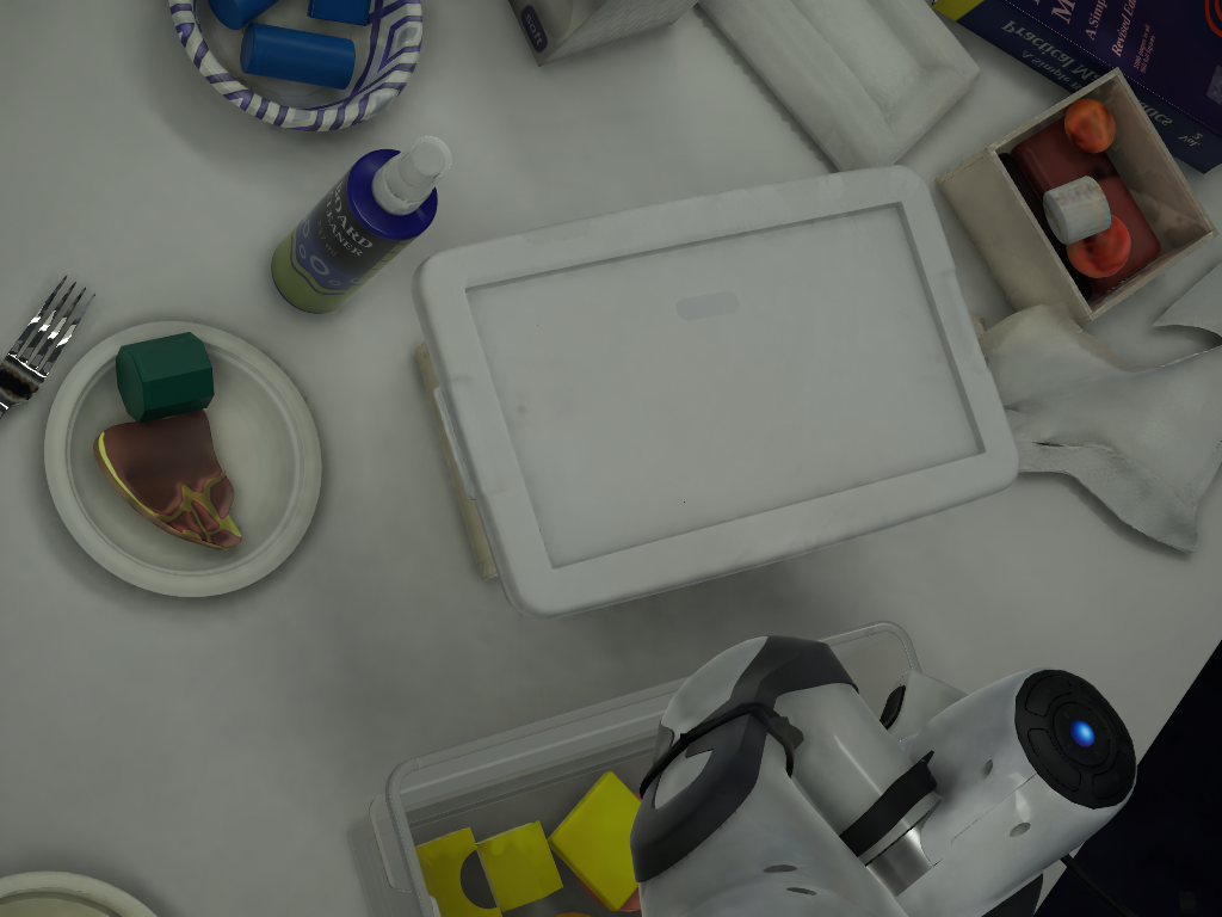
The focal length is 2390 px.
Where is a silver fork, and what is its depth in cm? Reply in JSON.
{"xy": [16, 386], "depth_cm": 127.2}
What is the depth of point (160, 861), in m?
1.251
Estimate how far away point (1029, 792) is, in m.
1.060
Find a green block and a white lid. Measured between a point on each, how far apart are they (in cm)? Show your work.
Green block: pixel (148, 382), depth: about 126.4 cm
White lid: pixel (691, 467), depth: about 127.9 cm
Difference in the image plane: about 29.1 cm
Depth difference = 127.9 - 126.4 = 1.5 cm
Total distance = sqrt(difference in the image plane^2 + depth difference^2) = sqrt(29.1^2 + 1.5^2) = 29.1 cm
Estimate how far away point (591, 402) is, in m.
1.262
